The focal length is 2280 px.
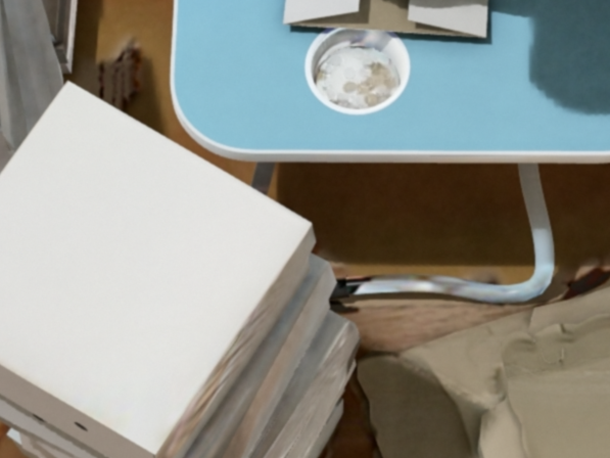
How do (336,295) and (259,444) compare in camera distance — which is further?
(336,295)

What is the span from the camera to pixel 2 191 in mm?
1512

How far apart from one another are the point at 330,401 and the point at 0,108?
32.8cm

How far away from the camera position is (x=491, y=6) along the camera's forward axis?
176.9cm

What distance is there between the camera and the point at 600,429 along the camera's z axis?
1.850m

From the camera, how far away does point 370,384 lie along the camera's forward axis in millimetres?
1897

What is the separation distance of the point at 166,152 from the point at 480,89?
31.8 cm

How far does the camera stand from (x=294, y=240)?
1503 mm

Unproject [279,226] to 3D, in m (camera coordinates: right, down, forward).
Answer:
(-0.017, -0.002, 1.507)

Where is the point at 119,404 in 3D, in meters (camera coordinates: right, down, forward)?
(-0.119, 0.112, 1.457)

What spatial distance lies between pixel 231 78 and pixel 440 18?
6.55 inches

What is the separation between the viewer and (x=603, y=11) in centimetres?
176.5

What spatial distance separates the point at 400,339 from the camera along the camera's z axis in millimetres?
1923

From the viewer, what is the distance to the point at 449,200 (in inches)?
77.73

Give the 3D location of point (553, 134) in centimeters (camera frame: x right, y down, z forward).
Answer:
(18.8, -7.2, 172.3)

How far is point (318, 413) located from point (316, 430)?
0.015m

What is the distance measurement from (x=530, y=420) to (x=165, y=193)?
0.472 metres

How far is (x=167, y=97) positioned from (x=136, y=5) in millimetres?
98

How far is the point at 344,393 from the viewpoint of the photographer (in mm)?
1905
